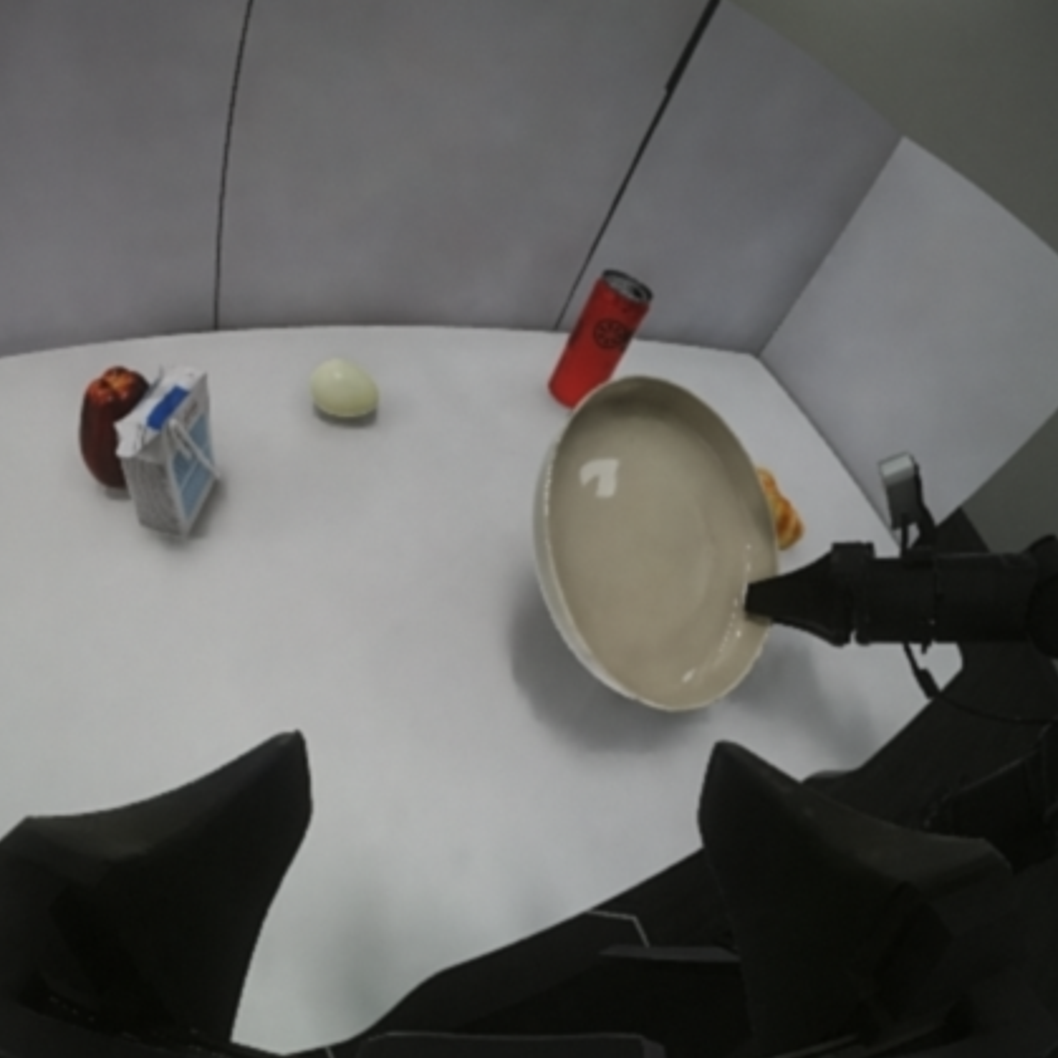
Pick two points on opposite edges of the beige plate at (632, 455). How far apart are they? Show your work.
Actual span ≈ 21.3 cm
Opposite edges: (613, 378), (696, 709)
Span in the image = √((696 − 613)² + (709 − 378)²) = 341 px
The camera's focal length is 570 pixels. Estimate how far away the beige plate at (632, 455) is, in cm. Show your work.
Distance = focal length × actual span / span in the image = 570 × 21.3 / 341 = 35.6 cm
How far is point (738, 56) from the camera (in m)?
0.401
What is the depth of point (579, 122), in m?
0.446
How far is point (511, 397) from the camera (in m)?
0.569
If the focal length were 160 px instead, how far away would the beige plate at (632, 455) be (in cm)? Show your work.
Distance = focal length × actual span / span in the image = 160 × 21.3 / 341 = 10.0 cm
